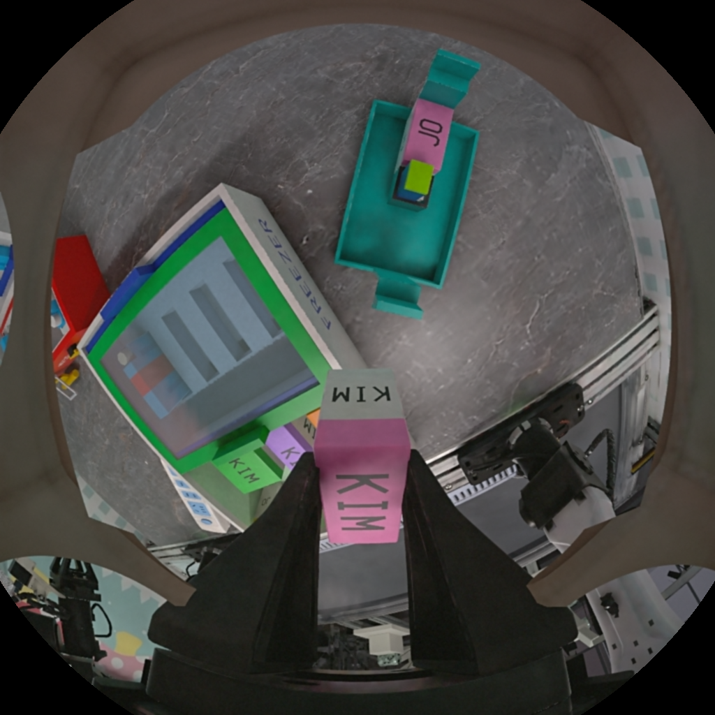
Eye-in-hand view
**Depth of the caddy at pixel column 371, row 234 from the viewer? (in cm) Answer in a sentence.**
Measured from the camera, the caddy at pixel column 371, row 234 is 25.3 centimetres away.

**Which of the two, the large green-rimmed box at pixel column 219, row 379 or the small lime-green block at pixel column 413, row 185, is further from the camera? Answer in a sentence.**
Checking the large green-rimmed box at pixel column 219, row 379 against the small lime-green block at pixel column 413, row 185, the farther from the camera turns out to be the large green-rimmed box.

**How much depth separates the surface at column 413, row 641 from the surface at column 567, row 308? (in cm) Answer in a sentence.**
Relative to the camera, the surface at column 567, row 308 is deeper than the surface at column 413, row 641 by 22.5 centimetres.

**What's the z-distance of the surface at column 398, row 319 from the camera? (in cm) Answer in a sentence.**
Seen from the camera, the surface at column 398, row 319 lies at a depth of 28.9 centimetres.

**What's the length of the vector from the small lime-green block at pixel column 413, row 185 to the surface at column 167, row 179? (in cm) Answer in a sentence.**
Measured in 3D, the distance from the small lime-green block at pixel column 413, row 185 to the surface at column 167, row 179 is 25.6 centimetres.

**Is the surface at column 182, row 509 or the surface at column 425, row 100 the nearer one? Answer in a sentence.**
Of the surface at column 182, row 509 and the surface at column 425, row 100, the lower depth value goes to the surface at column 425, row 100.

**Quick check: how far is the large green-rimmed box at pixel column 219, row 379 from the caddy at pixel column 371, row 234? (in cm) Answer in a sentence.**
In the real scene, the large green-rimmed box at pixel column 219, row 379 and the caddy at pixel column 371, row 234 are separated by 18.4 centimetres, point to point.

